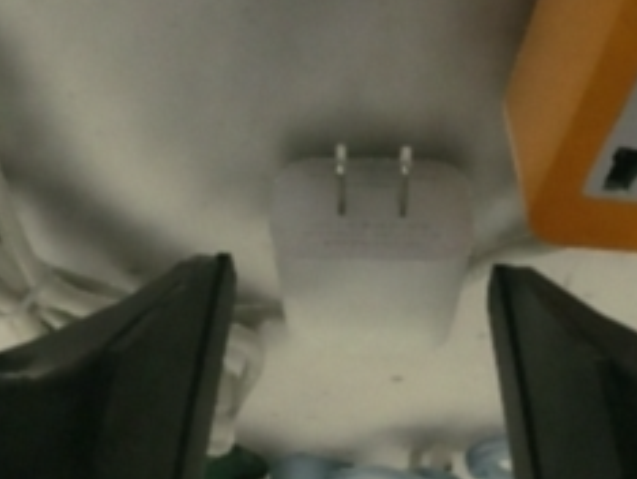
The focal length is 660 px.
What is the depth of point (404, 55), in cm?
12.6
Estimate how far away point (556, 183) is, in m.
0.107
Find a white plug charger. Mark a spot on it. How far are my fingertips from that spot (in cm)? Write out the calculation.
Where the fingertips would meet: pixel (361, 256), depth ≈ 14.3 cm
White plug charger: pixel (374, 287), depth ≈ 13.9 cm
Forward = object depth - fingertip depth = 13.9 - 14.3 = -0.4 cm
Right of the fingertips ≈ 0.3 cm
Down from the fingertips ≈ 0.6 cm
Distance = √(forward² + right² + down²) = √((-0.4)² + 0.3² + 0.6²) = 0.8 cm
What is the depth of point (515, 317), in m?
0.135
